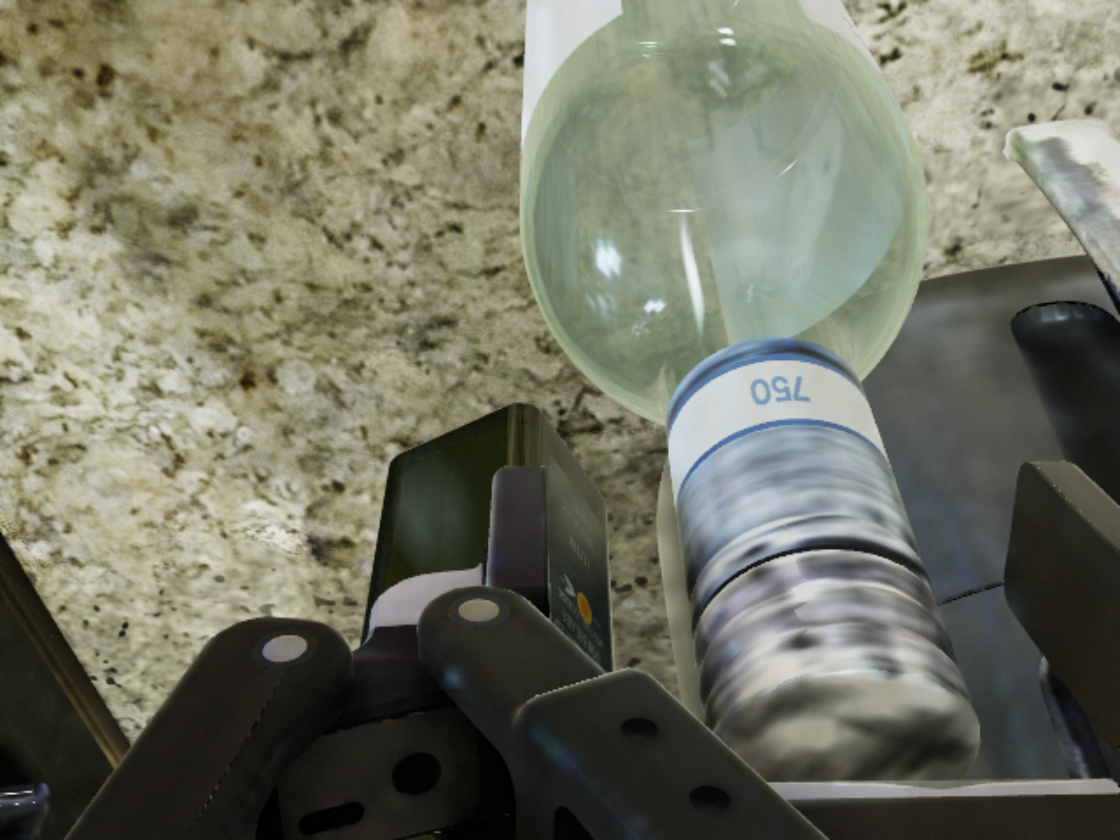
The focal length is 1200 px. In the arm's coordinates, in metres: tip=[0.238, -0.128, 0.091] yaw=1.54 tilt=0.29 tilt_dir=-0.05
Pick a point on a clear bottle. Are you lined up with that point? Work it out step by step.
Clear bottle: pixel (662, 123)
Spot straight below the gripper: (680, 93)
Error right in the picture ≈ -0.013 m
Error up in the picture ≈ 0.034 m (measured parallel to the ground, though from here the point appears below the landing spot)
Picture right, in the arm's axes = (cos(yaw), sin(yaw)) = (cos(1.54), sin(1.54)) = (0.031, 1.000)
Picture up, in the arm's axes = (-sin(yaw), cos(yaw)) = (-1.000, 0.031)
Move = error right × picture right + error up × picture up = -0.013 × (0.031, 1.000) + 0.034 × (-1.000, 0.031) = (-0.034, -0.012) m
Target = tip + move = (0.238, -0.128) + (-0.034, -0.012) = (0.204, -0.140) m
Length of the move = √((-0.034)² + (-0.012)²) = 0.036 m
Lined up (within 0.02 m)? 0.036 ≥ 0.02, so no
